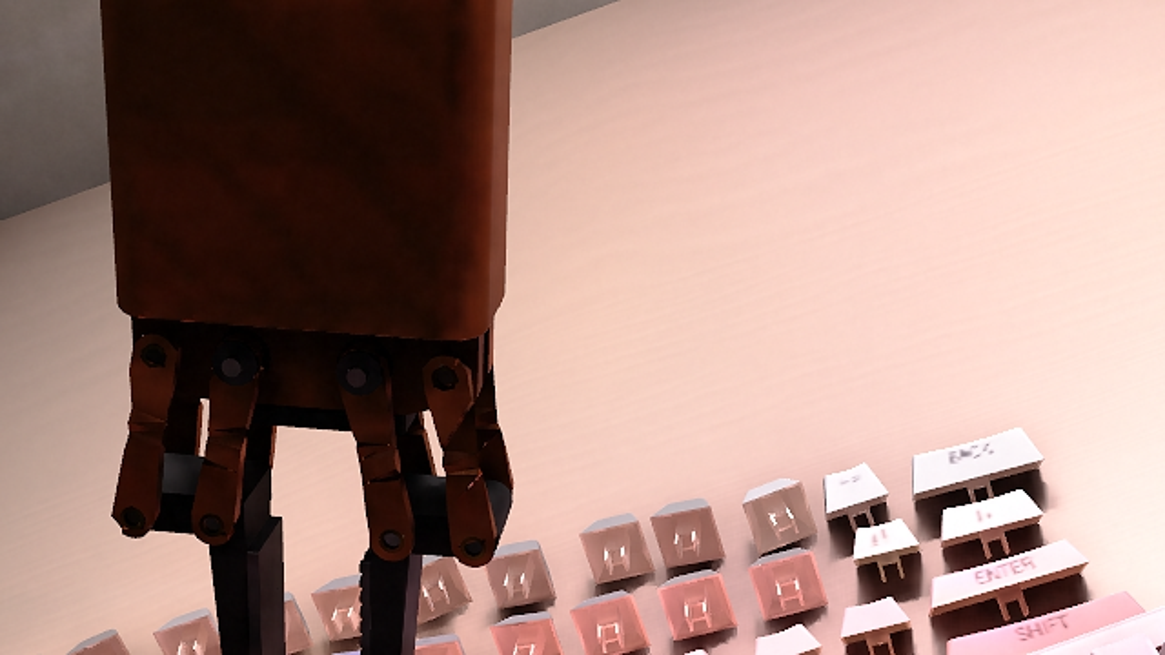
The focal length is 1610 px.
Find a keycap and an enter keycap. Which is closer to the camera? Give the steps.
Keycap: at (674, 526), depth ~ 48.6 cm
Enter keycap: at (987, 583), depth ~ 41.6 cm
Comparison: 41.6 < 48.6
Answer: enter keycap
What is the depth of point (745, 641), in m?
0.446
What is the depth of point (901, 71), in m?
0.704
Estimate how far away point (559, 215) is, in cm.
68.9
